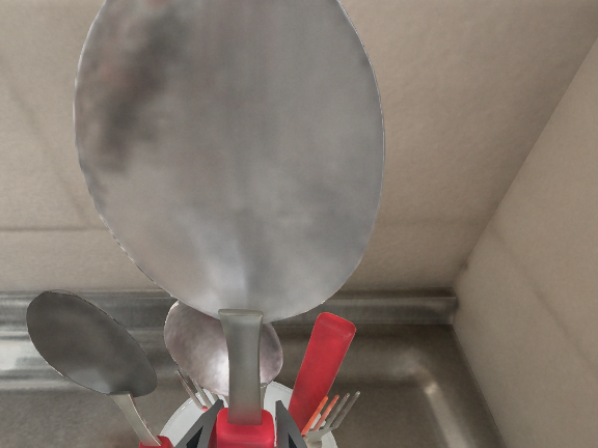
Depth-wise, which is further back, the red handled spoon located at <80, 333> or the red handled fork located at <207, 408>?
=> the red handled fork
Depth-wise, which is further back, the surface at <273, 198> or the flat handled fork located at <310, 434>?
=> the flat handled fork located at <310, 434>
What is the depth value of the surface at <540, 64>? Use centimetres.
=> 19.2 cm
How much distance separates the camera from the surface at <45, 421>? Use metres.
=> 0.255 m
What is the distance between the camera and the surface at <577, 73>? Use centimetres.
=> 19.6 cm
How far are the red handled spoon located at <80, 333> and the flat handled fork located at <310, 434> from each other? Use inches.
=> 4.4 in
